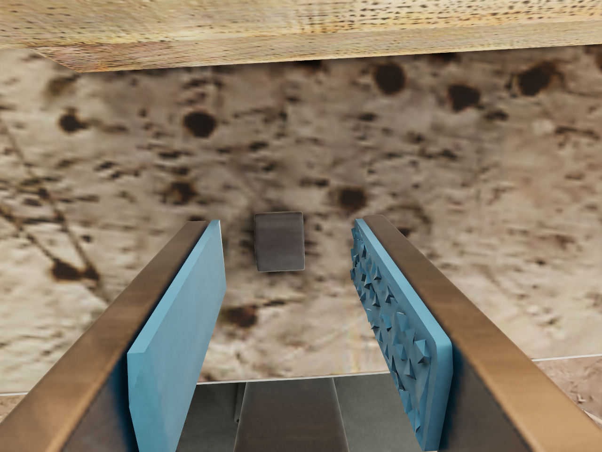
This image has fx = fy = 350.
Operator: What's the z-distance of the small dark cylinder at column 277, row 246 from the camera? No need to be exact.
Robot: Looks like 11 cm.
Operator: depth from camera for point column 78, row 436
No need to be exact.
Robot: Roughly 3 cm from the viewpoint.
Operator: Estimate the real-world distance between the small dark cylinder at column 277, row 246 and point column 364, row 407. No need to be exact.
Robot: Around 66 cm.
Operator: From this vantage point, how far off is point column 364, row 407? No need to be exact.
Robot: I'd say 66 cm.
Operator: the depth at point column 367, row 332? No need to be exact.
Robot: Estimated at 13 cm.
